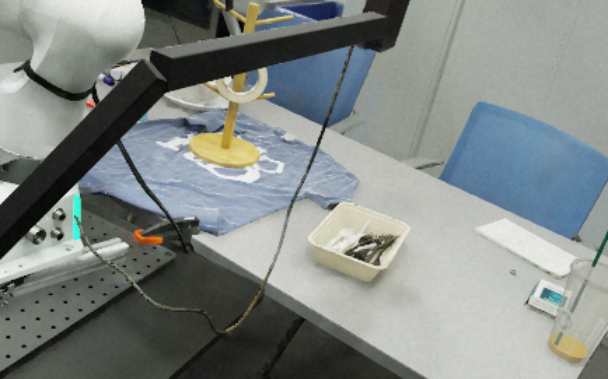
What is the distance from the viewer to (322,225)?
1423 millimetres

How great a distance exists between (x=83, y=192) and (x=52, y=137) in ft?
1.627

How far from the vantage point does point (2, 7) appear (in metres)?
0.908

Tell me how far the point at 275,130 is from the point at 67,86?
101.0 cm

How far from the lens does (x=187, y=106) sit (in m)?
1.936

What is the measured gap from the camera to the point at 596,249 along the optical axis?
74.42 inches

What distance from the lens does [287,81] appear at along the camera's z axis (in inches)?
101.84

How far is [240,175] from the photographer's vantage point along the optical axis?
163.8 cm

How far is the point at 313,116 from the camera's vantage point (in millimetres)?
2524

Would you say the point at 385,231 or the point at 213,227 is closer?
the point at 213,227

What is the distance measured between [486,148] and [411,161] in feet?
0.702

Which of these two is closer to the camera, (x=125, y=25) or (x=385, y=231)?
(x=125, y=25)

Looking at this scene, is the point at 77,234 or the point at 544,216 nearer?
the point at 77,234

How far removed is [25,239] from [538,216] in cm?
141.5

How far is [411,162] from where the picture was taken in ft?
7.044

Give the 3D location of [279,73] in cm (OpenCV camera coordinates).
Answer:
(-8.4, -40.2, 260.1)

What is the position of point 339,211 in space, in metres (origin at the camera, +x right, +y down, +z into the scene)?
(0.071, 0.045, 1.509)
